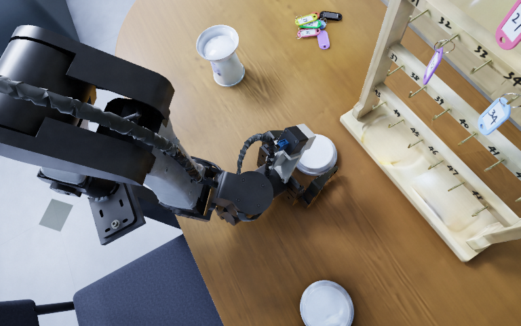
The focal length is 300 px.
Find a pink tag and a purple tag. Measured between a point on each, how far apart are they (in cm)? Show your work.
Pink tag: pixel (306, 34), depth ≈ 65.3 cm
Purple tag: pixel (437, 56), depth ≈ 30.6 cm
Offset in the image plane ≈ 18.8 cm
Depth offset = 65.3 - 30.6 = 34.7 cm
Distance = √(offset in the image plane² + depth offset²) = √(18.8² + 34.7²) = 39.5 cm
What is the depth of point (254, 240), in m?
0.520
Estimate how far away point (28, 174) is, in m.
1.427
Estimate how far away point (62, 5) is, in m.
1.648
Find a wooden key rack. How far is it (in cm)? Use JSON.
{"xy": [429, 186], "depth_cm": 49.4}
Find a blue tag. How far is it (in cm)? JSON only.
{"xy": [496, 111], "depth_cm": 28.2}
